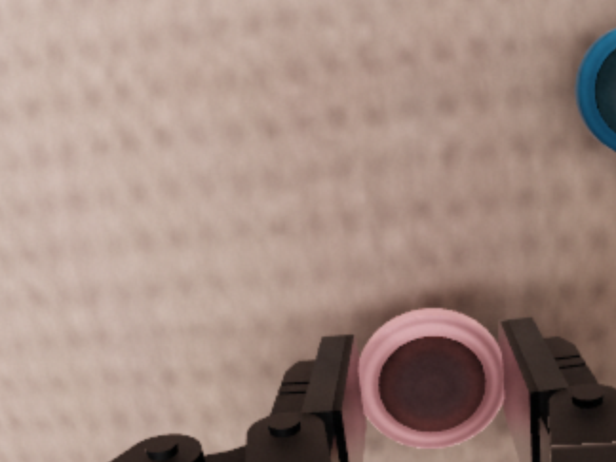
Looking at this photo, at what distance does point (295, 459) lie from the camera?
4.04 inches

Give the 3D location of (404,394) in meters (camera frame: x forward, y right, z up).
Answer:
(0.151, 0.019, -0.034)

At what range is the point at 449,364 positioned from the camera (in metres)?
0.148

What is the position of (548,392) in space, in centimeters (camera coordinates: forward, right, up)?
(11.3, 3.8, -2.6)

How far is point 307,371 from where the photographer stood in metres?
0.144

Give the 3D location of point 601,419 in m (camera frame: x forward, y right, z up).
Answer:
(0.099, 0.041, -0.028)

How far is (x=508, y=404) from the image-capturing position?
0.143 meters

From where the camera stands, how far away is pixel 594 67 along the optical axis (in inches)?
5.75

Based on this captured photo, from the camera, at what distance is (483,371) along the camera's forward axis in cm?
14.8

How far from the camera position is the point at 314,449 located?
4.12 inches

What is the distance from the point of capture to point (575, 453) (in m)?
0.083

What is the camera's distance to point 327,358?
0.139 m

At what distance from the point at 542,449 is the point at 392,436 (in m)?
0.046
